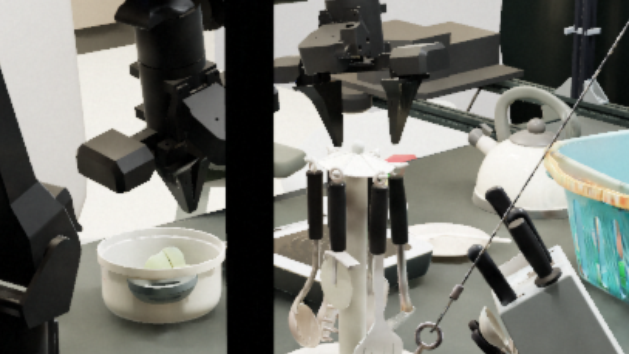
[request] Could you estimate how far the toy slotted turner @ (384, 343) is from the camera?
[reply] 164 cm
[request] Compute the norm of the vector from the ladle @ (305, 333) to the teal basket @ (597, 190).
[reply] 31 cm
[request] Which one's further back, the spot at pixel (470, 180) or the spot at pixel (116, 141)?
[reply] The spot at pixel (470, 180)
